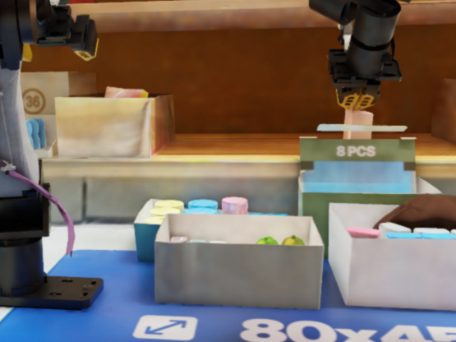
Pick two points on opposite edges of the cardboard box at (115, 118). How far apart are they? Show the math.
True span ≈ 10.4 cm
Endpoints: (115, 97), (115, 157)
Span in the image = 157 - 97 = 60 px
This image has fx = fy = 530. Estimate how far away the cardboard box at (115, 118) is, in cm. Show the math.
Depth = focal length · true span / span in the image = 530 · 10.4 / 60 = 91.9 cm
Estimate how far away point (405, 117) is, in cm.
124.2
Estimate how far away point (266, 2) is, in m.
0.884
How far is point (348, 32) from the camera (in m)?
0.874
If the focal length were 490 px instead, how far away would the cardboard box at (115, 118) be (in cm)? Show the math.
Depth = focal length · true span / span in the image = 490 · 10.4 / 60 = 84.9 cm
